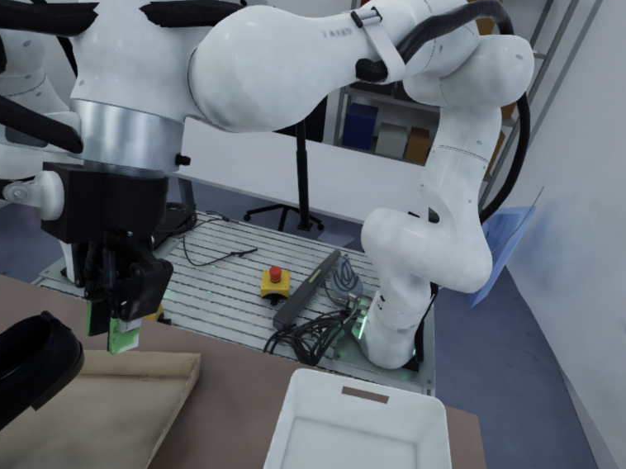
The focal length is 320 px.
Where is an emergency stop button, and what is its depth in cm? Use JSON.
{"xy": [272, 278], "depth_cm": 87.3}
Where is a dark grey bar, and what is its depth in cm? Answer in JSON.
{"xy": [283, 318], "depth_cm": 81.0}
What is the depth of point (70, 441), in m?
0.416
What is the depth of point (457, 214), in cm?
56.6
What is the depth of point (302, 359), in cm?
73.8
